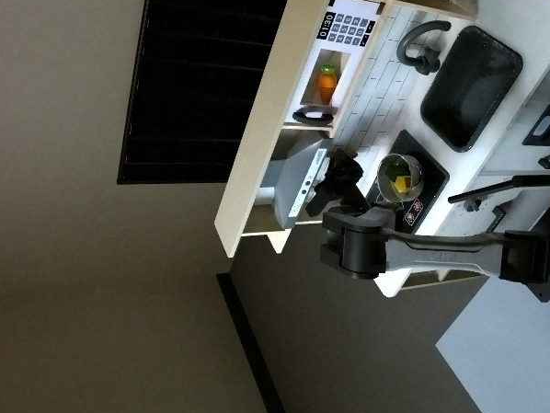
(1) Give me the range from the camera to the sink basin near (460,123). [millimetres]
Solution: It's 1164 millimeters away.
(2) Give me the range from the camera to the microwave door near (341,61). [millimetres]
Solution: It's 982 millimeters away.
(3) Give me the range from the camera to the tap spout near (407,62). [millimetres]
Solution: It's 1109 millimeters away.
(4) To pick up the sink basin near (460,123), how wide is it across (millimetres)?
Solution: About 242 millimeters, judging by the image.
